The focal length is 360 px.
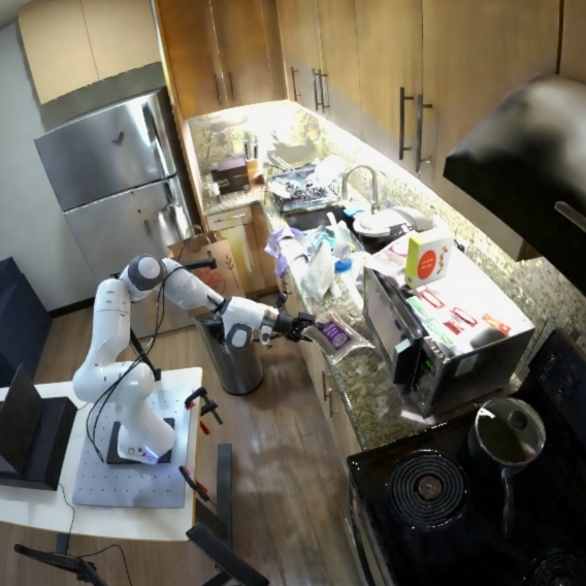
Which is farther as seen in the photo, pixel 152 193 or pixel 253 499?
pixel 152 193

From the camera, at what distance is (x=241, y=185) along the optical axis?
2407mm

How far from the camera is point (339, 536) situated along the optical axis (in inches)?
56.48

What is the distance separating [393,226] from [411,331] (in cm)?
50.9

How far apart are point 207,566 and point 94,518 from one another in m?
0.78

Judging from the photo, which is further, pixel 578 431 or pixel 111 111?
pixel 111 111

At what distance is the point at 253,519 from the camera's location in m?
1.55

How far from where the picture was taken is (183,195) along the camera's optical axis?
210.5cm

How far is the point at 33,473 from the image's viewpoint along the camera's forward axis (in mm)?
947

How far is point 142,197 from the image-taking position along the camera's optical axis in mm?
1962

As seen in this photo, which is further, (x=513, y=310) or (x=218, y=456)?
(x=218, y=456)

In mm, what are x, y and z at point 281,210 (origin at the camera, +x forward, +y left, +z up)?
(2099, 70, 485)

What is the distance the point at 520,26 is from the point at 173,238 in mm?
2106

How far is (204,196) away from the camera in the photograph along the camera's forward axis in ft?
8.02

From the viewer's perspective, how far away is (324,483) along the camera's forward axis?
5.472 feet

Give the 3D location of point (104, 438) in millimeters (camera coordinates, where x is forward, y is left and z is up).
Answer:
(1138, 706, -527)

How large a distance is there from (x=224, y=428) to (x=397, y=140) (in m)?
1.76
